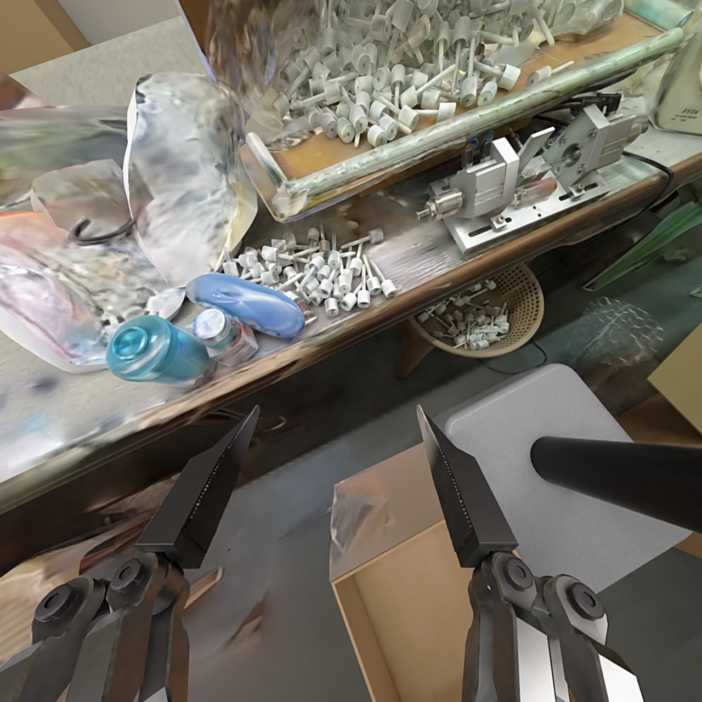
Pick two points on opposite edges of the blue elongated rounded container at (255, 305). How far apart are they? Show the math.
Real size ≈ 17.2 cm
Endpoints: (192, 279), (304, 325)
Apparent size = √((304 - 192)² + (325 - 279)²) = 121 px
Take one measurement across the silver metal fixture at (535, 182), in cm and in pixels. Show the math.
Real size ≈ 13.8 cm
Endpoints: (516, 133), (550, 218)
Apparent size = √((550 - 516)² + (218 - 133)²) = 92 px
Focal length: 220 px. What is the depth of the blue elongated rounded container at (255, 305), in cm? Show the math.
Depth = focal length · real size / apparent size = 220 · 17.2 / 121 = 31.3 cm
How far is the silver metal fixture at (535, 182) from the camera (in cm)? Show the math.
Depth = focal length · real size / apparent size = 220 · 13.8 / 92 = 33.0 cm
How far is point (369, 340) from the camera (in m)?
1.071
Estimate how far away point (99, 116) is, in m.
0.354
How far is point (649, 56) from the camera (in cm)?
31.8
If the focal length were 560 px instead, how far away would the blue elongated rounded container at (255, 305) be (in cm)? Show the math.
Depth = focal length · real size / apparent size = 560 · 17.2 / 121 = 79.6 cm
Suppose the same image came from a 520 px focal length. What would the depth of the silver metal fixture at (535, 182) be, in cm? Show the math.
Depth = focal length · real size / apparent size = 520 · 13.8 / 92 = 78.0 cm
